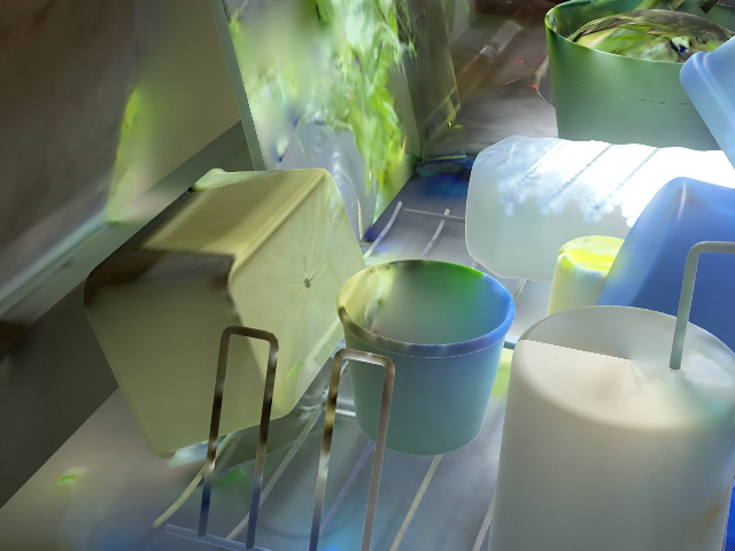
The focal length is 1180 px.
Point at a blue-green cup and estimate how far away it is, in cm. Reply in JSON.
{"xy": [456, 321], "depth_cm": 52.9}
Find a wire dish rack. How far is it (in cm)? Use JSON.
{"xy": [368, 527], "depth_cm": 43.2}
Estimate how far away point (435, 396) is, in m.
0.48
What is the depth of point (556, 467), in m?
0.35
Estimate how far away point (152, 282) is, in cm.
47.0
